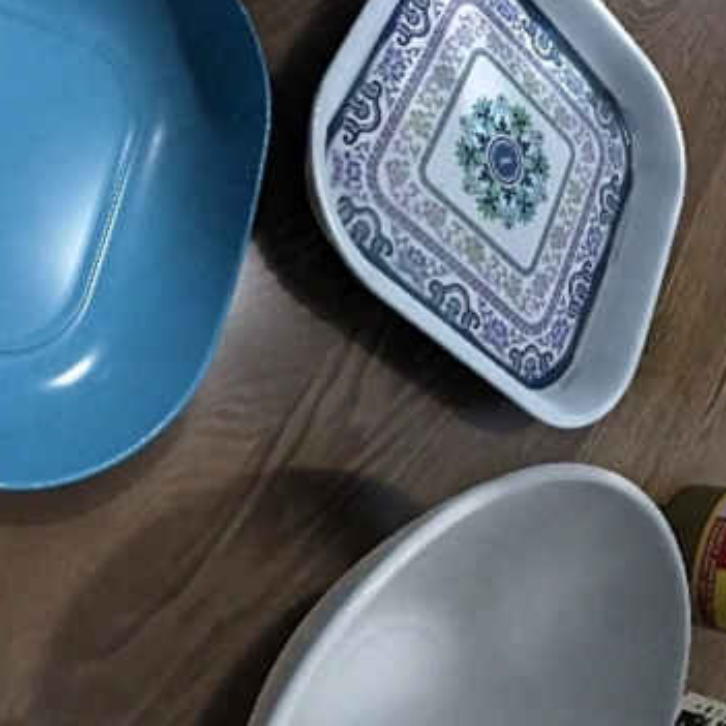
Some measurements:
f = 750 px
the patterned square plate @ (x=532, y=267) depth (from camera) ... 24.8 centimeters.
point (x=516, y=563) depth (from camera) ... 20.2 centimeters.
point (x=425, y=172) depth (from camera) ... 22.0 centimeters.
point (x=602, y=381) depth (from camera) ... 25.0 centimeters.
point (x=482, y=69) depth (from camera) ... 23.4 centimeters.
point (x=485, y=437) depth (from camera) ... 24.4 centimeters.
